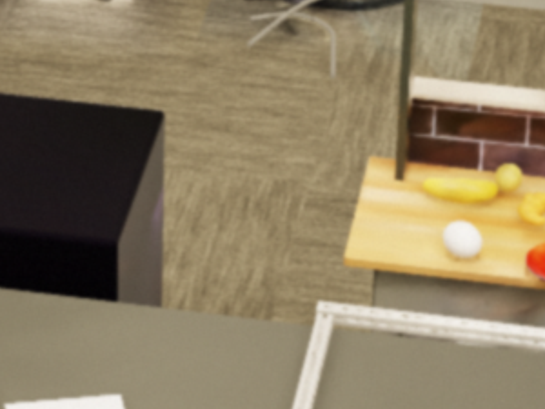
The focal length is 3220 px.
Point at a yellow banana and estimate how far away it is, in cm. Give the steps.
Pixel: (456, 195)
Endpoints: (425, 190), (497, 190)
Size in pixels = 497 − 425 = 72 px
Real size ≈ 9.2 cm
Distance from the camera = focal length × real size / size in pixels = 3220 × 9.2 / 72 = 411.4 cm
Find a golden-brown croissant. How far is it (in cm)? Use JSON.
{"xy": [535, 209], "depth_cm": 410.3}
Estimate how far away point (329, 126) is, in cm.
537.9
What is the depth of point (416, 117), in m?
4.195
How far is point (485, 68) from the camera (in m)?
5.534
